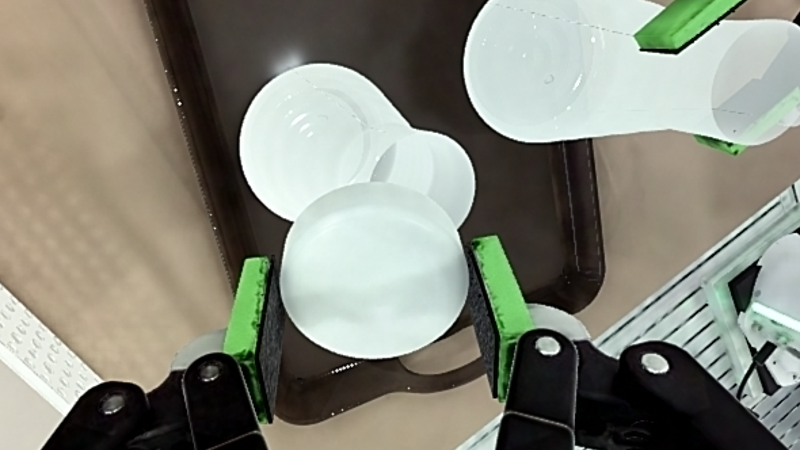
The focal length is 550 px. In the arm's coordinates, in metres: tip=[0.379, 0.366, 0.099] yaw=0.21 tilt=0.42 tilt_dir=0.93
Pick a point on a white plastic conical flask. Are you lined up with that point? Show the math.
White plastic conical flask: at (583, 86)
Going straight down, the gripper lands at: (270, 176)
Gap right in the image ≈ 0.141 m
Gap up in the image ≈ 0.039 m
Image right, in the arm's axes = (cos(yaw), sin(yaw)) = (cos(0.21), sin(0.21)) = (0.978, 0.208)
Image up, in the arm's axes = (-sin(yaw), cos(yaw)) = (-0.208, 0.978)
Move = gap right · image right + gap up · image up = 0.141 · (0.978, 0.208) + 0.039 · (-0.208, 0.978) = (0.130, 0.067) m
Target = tip + move = (0.379, 0.366) + (0.130, 0.067) = (0.509, 0.433) m
Distance to move = √(0.130² + 0.067²) = 0.146 m
Lined up (within 0.02 m)? 0.146 ≥ 0.02, so no
